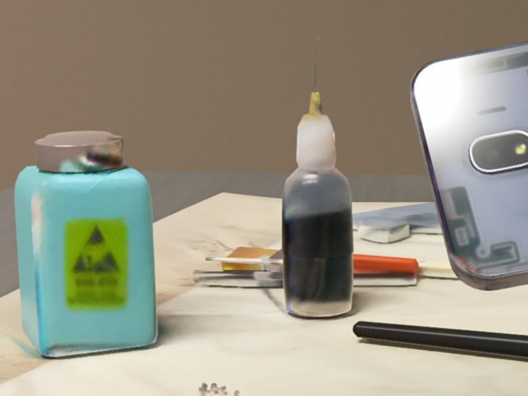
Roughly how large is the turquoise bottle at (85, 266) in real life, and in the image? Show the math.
Physical span ≈ 8.2 cm
Edge pixels: (82, 174), (89, 352)
Span in pixels = sqrt((89 - 82)^2 + (352 - 174)^2) = 178 px
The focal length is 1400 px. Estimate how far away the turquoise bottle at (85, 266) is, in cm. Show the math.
Distance = focal length * physical span / span in pixels = 1400 * 8.2 / 178 = 64.5 cm
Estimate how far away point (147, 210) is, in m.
0.639
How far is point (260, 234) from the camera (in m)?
0.909
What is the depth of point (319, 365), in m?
0.615
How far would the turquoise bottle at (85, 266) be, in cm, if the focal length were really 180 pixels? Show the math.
Distance = focal length * physical span / span in pixels = 180 * 8.2 / 178 = 8.3 cm
